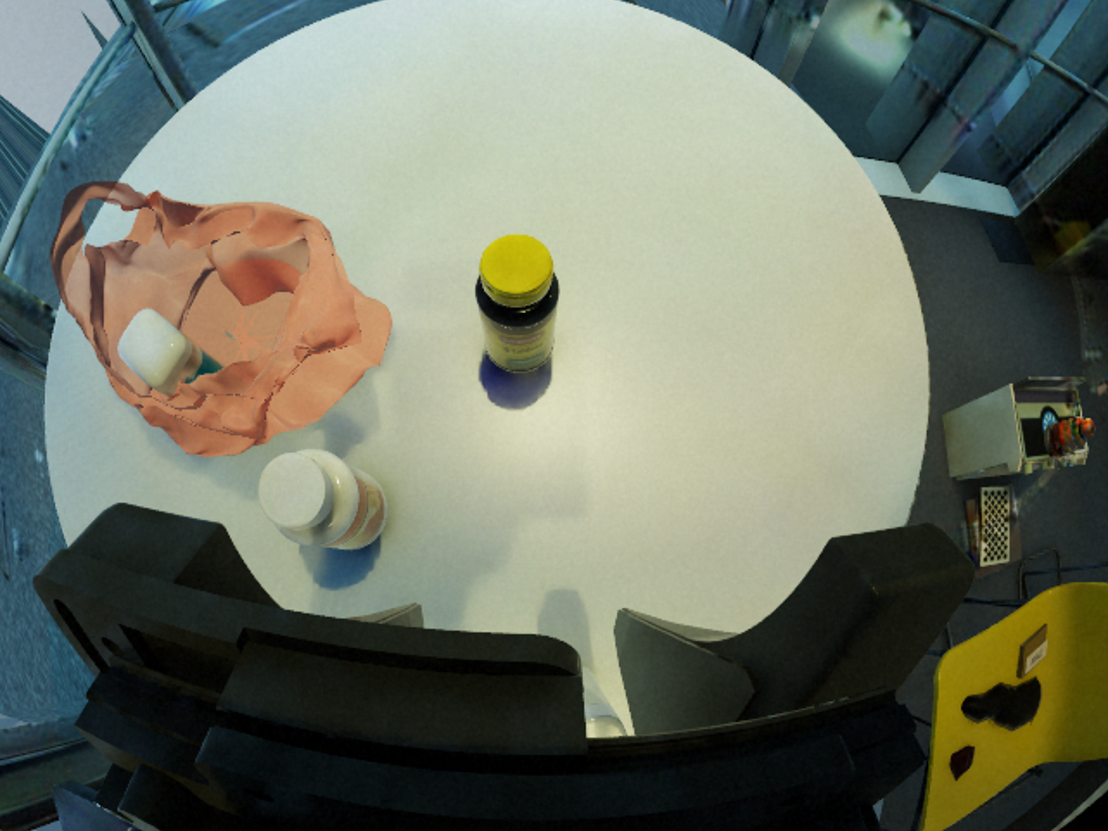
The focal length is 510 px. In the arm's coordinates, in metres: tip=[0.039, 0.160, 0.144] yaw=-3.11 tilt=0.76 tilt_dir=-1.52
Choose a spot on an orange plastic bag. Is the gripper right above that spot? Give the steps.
Orange plastic bag: pixel (318, 349)
Going straight down, the gripper lands at: (524, 587)
Offset right in the picture ≈ -0.113 m
Offset up in the picture ≈ 0.123 m
Picture right, in the arm's axes = (cos(yaw), sin(yaw)) = (cos(-3.11), sin(-3.11)) = (-1.000, -0.032)
Picture up, in the arm's axes = (-sin(yaw), cos(yaw)) = (0.032, -1.000)
Move = offset right × picture right + offset up × picture up = -0.113 × (-1.000, -0.032) + 0.123 × (0.032, -1.000) = (0.117, -0.119) m
New position = tip + move = (0.039, 0.160) + (0.117, -0.119) = (0.156, 0.041) m
Length of the move = √(0.117² + (-0.119)²) = 0.167 m
Lined up (within 0.02 m)? 0.167 ≥ 0.02, so no
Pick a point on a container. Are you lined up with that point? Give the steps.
Container: pixel (165, 353)
Going straight down, the gripper lands at: (524, 587)
Offset right in the picture ≈ -0.225 m
Offset up in the picture ≈ 0.119 m
Picture right, in the arm's axes = (cos(yaw), sin(yaw)) = (cos(-3.11), sin(-3.11)) = (-1.000, -0.032)
Picture up, in the arm's axes = (-sin(yaw), cos(yaw)) = (0.032, -1.000)
Move = offset right × picture right + offset up × picture up = -0.225 × (-1.000, -0.032) + 0.119 × (0.032, -1.000) = (0.229, -0.112) m
New position = tip + move = (0.039, 0.160) + (0.229, -0.112) = (0.268, 0.048) m
Length of the move = √(0.229² + (-0.112)²) = 0.255 m
Lined up (within 0.02 m)? 0.255 ≥ 0.02, so no
